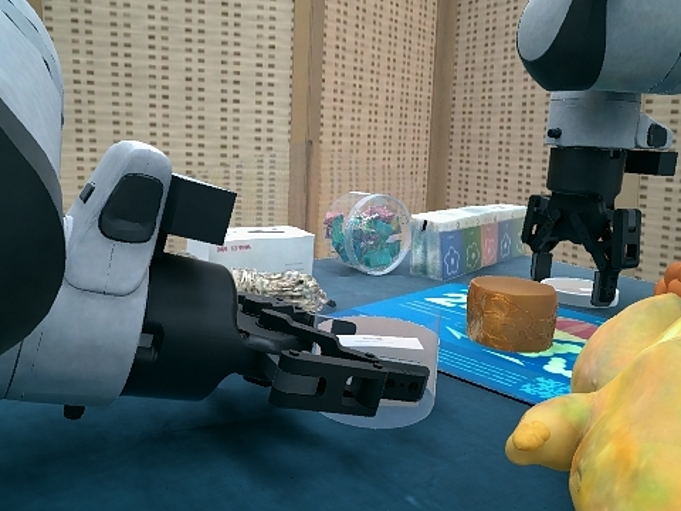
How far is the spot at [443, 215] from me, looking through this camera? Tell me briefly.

The spot at [443, 215] appears at a camera distance of 760mm.

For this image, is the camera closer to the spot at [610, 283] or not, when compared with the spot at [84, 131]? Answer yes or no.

Yes

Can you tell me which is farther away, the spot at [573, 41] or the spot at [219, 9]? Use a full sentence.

Between the spot at [573, 41] and the spot at [219, 9], the more distant from the lens is the spot at [219, 9].

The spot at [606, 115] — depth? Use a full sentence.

In camera coordinates, the spot at [606, 115] has a depth of 596mm.

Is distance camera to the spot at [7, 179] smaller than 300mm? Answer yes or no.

Yes

